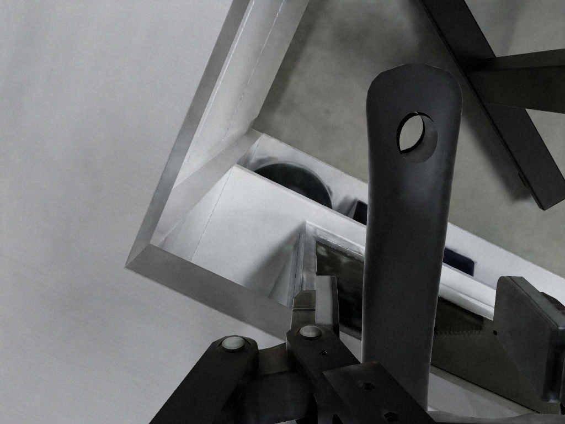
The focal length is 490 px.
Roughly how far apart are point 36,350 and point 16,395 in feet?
0.11

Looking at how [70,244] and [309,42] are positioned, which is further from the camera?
[309,42]

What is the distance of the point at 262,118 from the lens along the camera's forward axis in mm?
1141

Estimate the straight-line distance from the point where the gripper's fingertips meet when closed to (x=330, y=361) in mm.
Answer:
68

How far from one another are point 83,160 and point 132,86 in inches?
1.73

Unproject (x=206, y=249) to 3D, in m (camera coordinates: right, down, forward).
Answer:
(-0.108, 0.053, 0.690)

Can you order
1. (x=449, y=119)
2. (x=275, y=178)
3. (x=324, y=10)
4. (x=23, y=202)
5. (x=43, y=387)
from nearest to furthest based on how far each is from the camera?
(x=449, y=119) → (x=23, y=202) → (x=43, y=387) → (x=275, y=178) → (x=324, y=10)

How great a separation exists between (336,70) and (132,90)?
3.067 ft

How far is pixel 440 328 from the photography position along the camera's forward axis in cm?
50.5

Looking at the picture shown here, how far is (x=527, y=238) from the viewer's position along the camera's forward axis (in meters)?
1.17

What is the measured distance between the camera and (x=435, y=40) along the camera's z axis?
1.07 m

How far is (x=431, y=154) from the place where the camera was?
140 millimetres

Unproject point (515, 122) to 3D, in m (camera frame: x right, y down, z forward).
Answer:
(0.493, -0.189, 1.034)

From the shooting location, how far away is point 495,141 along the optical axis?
1.12 meters

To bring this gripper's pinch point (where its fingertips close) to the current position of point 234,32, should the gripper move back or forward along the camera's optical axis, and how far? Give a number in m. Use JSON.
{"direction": "forward", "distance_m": 0.080}

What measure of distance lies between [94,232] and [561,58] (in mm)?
658

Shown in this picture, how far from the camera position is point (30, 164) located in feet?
0.78

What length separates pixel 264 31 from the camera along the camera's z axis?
0.57 metres

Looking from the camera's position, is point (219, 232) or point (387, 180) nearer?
point (387, 180)

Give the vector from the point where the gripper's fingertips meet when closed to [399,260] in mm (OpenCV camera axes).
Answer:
(-9, -15, -22)

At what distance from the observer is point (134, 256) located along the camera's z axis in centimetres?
26.0

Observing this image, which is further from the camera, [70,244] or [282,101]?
[282,101]

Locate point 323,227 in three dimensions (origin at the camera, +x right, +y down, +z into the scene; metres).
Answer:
(0.056, 0.021, 0.671)

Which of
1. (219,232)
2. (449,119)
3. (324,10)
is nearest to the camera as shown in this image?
(449,119)

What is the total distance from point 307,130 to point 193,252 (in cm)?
55.6

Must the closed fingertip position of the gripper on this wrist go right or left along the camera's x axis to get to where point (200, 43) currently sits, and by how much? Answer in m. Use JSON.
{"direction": "left", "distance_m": 0.081}

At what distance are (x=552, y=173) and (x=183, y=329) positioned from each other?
1.03 meters
